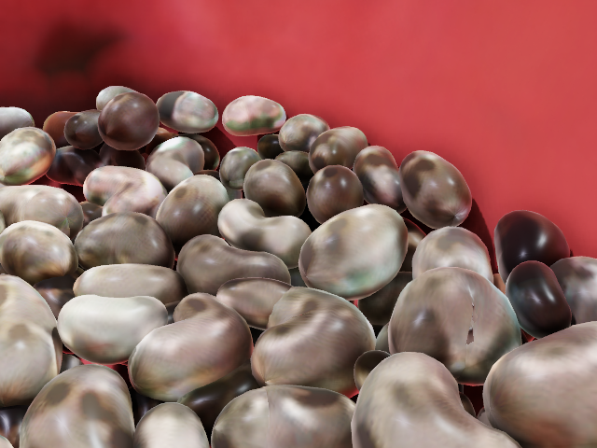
How far does point [567, 187] lie from the point of view of this shot, in millimetres?

142 mm

Checking: how far is point [47, 265] from my camera right now, in millimetres?

155 mm

Camera distance of point [73, 6], in millimetres?

231 mm

